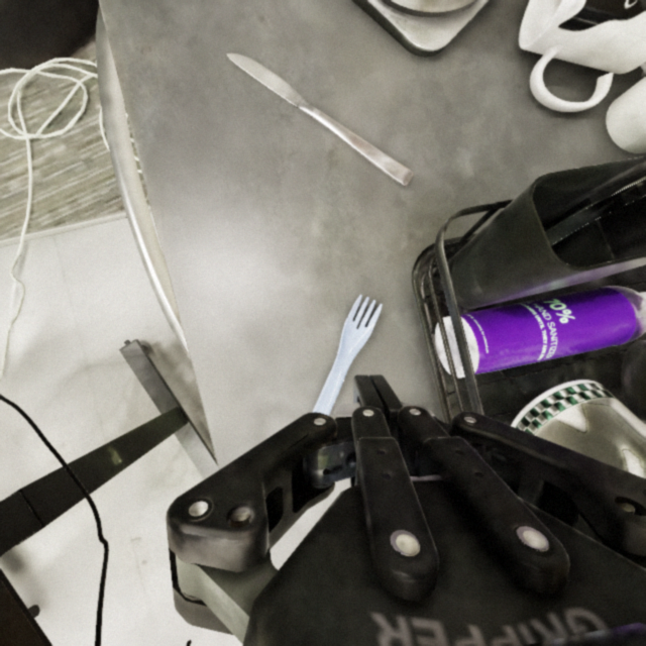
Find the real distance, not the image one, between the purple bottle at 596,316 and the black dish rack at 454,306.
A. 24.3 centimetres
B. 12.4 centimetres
B
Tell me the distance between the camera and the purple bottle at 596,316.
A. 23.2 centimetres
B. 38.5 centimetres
A
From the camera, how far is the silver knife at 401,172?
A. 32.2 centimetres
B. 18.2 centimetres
A
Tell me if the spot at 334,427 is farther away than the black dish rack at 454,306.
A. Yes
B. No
B
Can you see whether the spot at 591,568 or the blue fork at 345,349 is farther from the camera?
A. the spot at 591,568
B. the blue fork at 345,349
B
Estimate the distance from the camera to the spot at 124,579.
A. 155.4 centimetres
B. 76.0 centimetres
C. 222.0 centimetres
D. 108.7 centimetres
D
